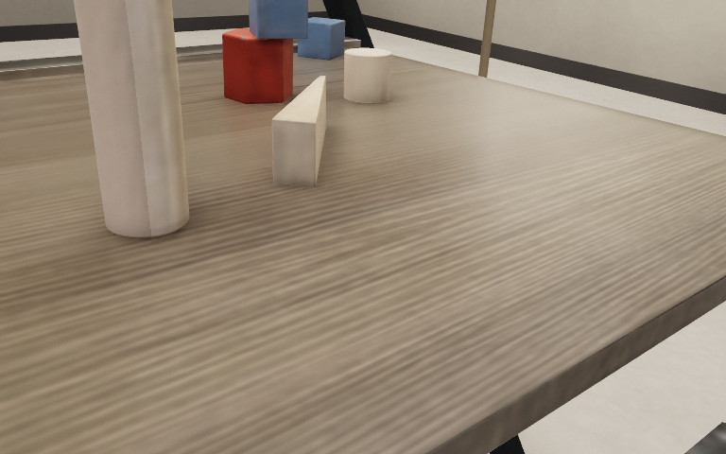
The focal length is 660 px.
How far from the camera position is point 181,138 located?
232 millimetres

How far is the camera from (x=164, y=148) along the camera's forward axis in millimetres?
224

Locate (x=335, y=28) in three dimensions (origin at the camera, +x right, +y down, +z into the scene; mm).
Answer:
(-23, -161, 537)

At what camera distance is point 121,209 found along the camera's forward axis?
8.98 inches

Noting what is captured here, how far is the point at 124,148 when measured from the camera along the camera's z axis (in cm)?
21.8

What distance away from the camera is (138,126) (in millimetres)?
216

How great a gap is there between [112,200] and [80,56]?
1.005ft

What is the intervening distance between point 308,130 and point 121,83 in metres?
0.09

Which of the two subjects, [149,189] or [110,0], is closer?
[110,0]

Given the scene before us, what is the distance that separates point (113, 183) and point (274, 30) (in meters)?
0.19

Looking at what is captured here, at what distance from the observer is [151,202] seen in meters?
0.23

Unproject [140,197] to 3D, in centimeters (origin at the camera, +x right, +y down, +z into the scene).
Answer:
(-7.6, -1.0, 22.6)

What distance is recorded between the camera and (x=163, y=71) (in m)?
0.21

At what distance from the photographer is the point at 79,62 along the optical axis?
0.46m

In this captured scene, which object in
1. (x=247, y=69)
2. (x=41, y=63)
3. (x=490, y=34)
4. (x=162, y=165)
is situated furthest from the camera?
(x=490, y=34)

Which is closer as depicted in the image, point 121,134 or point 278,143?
point 121,134
